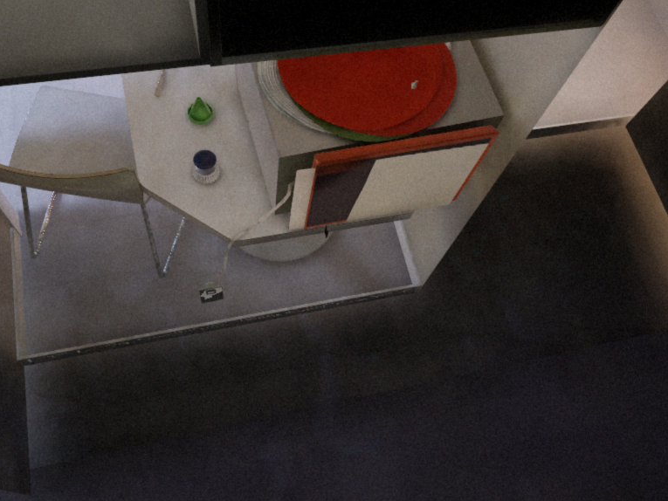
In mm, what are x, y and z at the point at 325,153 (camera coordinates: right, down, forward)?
(-19, -210, 1394)

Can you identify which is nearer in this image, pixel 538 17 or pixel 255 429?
pixel 538 17

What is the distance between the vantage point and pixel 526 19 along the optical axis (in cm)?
109.6

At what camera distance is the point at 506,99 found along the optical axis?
5.053ft

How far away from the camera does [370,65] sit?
1.517 metres

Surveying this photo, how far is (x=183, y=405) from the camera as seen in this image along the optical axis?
2.163 metres

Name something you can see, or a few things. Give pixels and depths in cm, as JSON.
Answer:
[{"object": "green cone", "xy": [196, 115], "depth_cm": 175.4}, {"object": "round woven place mat", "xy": [272, 84], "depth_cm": 147.3}, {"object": "rectangular panel", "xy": [398, 174], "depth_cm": 151.4}, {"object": "green place mat", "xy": [359, 135], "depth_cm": 143.9}, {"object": "shallow rectangular box", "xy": [344, 165], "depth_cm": 140.6}, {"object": "red place mat", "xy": [405, 127], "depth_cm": 146.3}]

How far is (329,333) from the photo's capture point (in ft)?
7.630

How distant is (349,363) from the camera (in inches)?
90.18

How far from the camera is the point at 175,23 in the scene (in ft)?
3.354

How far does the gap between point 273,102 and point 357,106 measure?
190 mm

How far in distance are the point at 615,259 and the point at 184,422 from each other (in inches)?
69.79

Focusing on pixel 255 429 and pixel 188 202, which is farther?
pixel 255 429

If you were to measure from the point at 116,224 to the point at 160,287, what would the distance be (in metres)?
0.303

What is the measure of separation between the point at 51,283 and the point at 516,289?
171.6 centimetres

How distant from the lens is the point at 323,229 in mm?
1710

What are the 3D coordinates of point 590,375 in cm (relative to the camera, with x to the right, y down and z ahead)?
(94.9, 46.3, 238.4)
